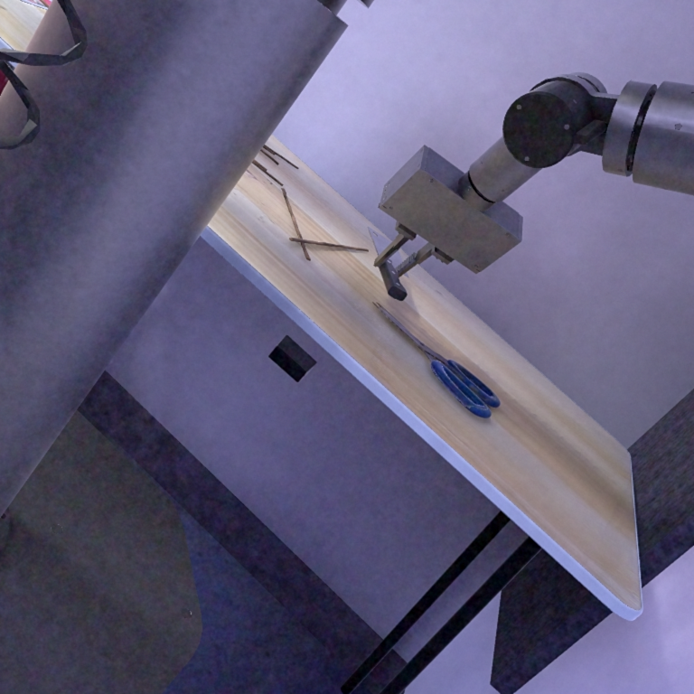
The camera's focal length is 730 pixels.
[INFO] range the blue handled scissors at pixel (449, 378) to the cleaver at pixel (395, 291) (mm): 117
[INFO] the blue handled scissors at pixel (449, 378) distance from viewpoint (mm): 836
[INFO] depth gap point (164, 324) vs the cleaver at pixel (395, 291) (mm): 602
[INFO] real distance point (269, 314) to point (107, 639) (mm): 767
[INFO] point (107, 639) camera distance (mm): 681
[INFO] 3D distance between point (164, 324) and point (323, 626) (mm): 675
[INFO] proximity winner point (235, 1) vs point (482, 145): point (235, 1)
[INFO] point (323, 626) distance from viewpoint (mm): 1446
